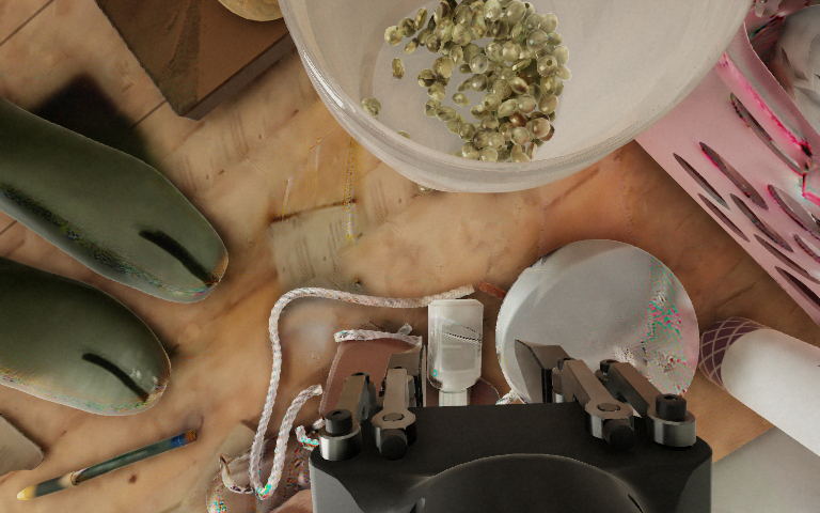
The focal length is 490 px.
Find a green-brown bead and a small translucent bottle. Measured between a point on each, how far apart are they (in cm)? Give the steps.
Green-brown bead: pixel (508, 90), depth ≈ 28.0 cm
Small translucent bottle: pixel (456, 324), depth ≈ 29.9 cm
Offset in the image plane ≈ 13.9 cm
Depth offset = 29.9 − 28.0 = 1.9 cm
Straight-line distance = √(offset in the image plane² + depth offset²) = √(13.9² + 1.9²) = 14.0 cm
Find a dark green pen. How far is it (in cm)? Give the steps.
Location: (185, 436)
Opposite edges: (17, 498), (197, 435)
Size in pixels = √((197 − 17)² + (498 − 435)²) = 191 px
Real size ≈ 13.7 cm
Depth = focal length × real size ÷ size in pixels = 490 × 13.7 ÷ 191 = 35.1 cm
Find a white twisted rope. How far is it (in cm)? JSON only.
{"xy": [296, 404], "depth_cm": 29.6}
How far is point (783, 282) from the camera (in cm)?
27.3
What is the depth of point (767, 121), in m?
0.155
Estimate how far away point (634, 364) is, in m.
0.268
